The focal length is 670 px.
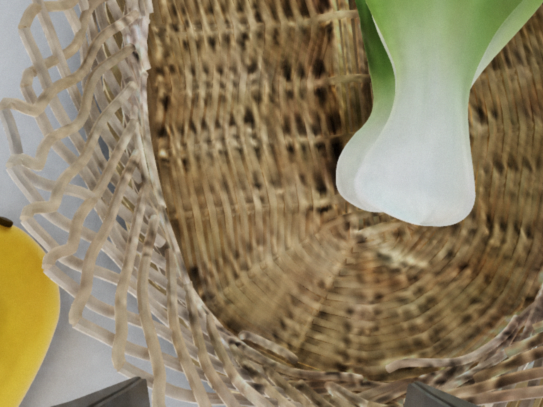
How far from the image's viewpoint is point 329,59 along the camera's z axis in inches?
10.90

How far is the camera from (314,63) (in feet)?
0.906

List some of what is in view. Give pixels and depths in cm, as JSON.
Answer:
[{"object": "green bok choy", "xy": [418, 63], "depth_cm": 22.8}]

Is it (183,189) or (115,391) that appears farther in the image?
(183,189)

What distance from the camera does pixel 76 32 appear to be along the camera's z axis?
24.8cm

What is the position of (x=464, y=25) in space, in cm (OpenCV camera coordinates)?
(6.5, -6.0, 22.6)

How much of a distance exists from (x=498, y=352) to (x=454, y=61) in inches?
4.11

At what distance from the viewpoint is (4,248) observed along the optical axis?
22.5 cm

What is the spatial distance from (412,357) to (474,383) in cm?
2.4

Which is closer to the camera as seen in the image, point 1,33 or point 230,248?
point 230,248

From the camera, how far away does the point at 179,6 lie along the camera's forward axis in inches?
11.10

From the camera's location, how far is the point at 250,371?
235 mm

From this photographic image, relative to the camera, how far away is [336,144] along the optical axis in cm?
27.0

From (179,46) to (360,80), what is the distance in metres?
0.076

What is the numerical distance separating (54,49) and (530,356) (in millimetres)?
196

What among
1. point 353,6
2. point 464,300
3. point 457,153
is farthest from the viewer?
point 353,6

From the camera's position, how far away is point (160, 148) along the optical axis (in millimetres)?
268

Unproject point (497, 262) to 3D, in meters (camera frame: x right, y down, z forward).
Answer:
(0.087, 0.023, 0.259)
